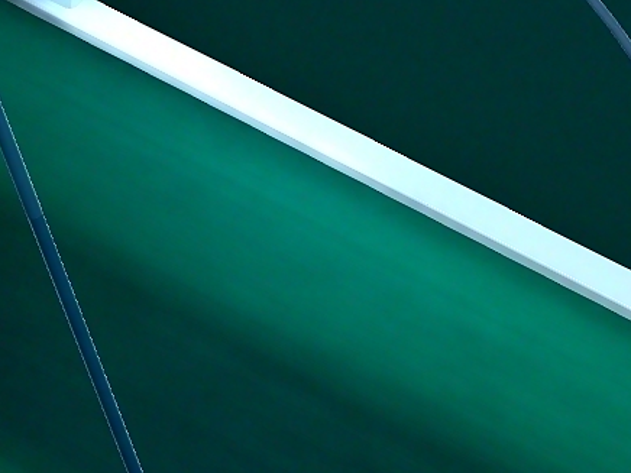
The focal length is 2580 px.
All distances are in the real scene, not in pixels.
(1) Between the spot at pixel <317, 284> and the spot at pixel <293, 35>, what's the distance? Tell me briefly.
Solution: Roughly 0.8 feet in a straight line.
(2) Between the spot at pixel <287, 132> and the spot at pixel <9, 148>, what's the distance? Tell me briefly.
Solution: Roughly 2.8 feet in a straight line.
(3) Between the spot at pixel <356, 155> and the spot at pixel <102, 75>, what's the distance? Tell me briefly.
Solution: Roughly 0.6 feet in a straight line.
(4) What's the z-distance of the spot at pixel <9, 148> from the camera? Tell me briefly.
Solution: Roughly 3.1 feet.
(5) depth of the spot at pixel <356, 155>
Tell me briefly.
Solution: Roughly 5.9 feet.
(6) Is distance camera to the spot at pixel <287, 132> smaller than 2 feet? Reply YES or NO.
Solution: NO.
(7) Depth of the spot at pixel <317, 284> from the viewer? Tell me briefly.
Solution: 5.7 feet from the camera.
